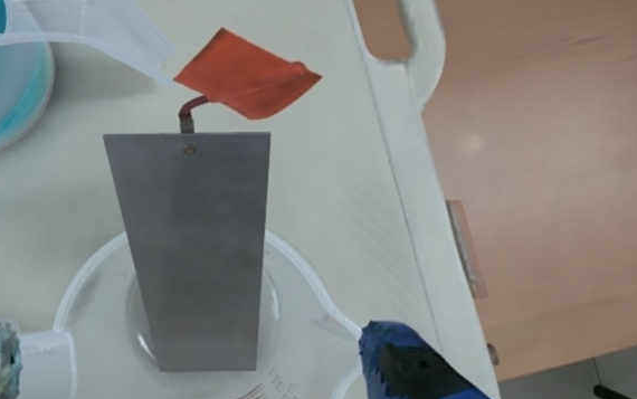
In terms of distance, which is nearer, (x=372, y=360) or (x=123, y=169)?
(x=372, y=360)

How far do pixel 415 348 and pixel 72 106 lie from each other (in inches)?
8.21

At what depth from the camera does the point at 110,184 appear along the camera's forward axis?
24.9cm

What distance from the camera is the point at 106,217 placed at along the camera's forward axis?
24.9 centimetres

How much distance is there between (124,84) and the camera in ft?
0.825

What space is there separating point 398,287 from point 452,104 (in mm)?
285

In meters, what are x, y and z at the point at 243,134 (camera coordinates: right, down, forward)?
(-0.020, -0.017, 0.140)

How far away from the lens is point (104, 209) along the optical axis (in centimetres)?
24.9

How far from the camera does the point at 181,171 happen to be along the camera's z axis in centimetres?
14.8

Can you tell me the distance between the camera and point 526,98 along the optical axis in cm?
52.4

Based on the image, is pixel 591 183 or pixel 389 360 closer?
pixel 389 360

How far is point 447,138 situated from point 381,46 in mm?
101

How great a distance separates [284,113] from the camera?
0.264 metres

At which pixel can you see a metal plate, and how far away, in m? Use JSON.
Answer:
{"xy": [218, 243], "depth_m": 0.175}

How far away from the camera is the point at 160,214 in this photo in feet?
0.528

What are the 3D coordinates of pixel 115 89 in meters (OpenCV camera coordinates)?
(-0.099, -0.053, 0.251)

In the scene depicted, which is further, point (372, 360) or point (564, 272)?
point (564, 272)

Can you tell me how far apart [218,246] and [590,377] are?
135.5 centimetres
